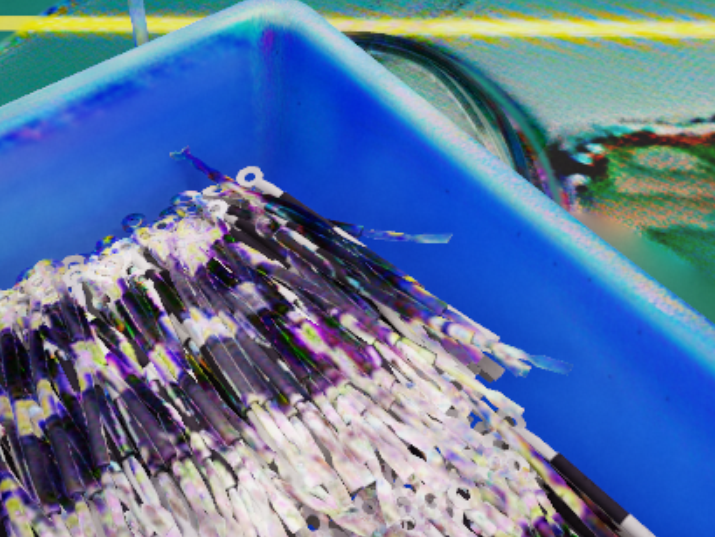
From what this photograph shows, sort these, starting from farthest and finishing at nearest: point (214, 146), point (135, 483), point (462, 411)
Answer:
point (214, 146)
point (462, 411)
point (135, 483)

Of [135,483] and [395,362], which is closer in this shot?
[135,483]

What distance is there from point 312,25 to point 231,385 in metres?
0.126

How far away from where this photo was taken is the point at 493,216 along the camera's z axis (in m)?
0.254

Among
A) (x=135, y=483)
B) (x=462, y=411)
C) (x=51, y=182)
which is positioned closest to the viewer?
(x=135, y=483)

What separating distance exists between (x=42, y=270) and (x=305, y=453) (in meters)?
0.101

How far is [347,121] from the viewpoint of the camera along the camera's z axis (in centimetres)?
28.8

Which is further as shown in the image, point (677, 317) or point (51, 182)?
point (51, 182)

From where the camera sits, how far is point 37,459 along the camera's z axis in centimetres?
21.5

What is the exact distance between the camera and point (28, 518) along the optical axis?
0.674ft

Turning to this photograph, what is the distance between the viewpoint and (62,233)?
28.0 centimetres

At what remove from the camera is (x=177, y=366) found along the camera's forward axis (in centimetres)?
23.3

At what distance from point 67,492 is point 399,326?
0.331 feet

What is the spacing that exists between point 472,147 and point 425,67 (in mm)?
150

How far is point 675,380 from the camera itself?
228mm

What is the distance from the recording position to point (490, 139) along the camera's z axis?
1.204 feet

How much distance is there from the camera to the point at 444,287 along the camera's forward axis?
28.0 centimetres

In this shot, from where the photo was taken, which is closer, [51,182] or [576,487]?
[576,487]

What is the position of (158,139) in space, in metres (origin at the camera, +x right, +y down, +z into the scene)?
(-0.067, -0.043, 0.288)

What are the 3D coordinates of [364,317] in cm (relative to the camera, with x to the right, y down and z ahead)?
(0.2, 1.4, 24.9)

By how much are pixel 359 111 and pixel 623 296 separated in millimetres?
102

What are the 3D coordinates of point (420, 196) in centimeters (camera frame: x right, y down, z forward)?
(1.9, -2.2, 27.4)
